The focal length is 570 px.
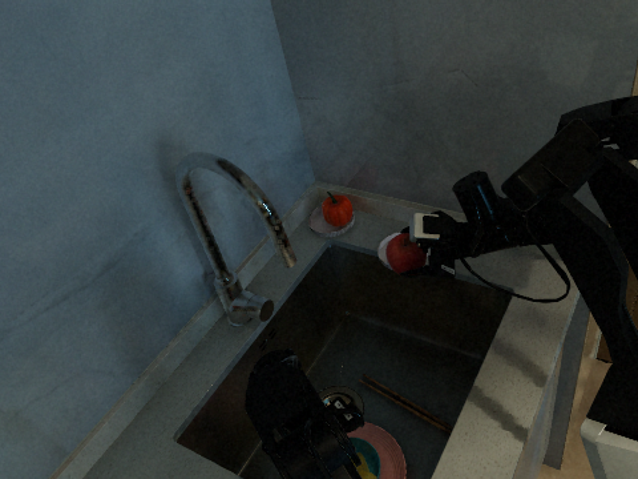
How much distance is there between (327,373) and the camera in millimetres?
1210

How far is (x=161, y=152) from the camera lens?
89.7 centimetres

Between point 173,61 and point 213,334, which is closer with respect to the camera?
point 173,61

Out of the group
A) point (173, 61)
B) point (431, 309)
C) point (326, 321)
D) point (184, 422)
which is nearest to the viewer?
point (173, 61)

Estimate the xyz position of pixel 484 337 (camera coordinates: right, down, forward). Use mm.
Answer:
(332, 196, 1121)

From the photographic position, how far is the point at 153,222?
91.7 centimetres

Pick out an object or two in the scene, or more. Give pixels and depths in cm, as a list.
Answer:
- chrome faucet (262,304): 99.6 cm
- orange pumpkin (339,210): 118.1 cm

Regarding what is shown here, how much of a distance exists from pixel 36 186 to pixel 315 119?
1.876ft

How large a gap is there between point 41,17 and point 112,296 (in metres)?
0.394

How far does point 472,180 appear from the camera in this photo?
2.768 feet

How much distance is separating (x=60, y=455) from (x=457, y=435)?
58.9 cm

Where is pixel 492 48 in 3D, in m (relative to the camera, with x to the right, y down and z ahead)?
(0.266, -0.293, 0.857)

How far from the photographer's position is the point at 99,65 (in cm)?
77.4

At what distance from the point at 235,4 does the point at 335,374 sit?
740mm

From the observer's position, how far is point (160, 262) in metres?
0.949

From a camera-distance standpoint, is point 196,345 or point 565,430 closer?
point 196,345

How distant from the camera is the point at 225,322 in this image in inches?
42.59

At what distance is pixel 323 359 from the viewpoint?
123.6 centimetres
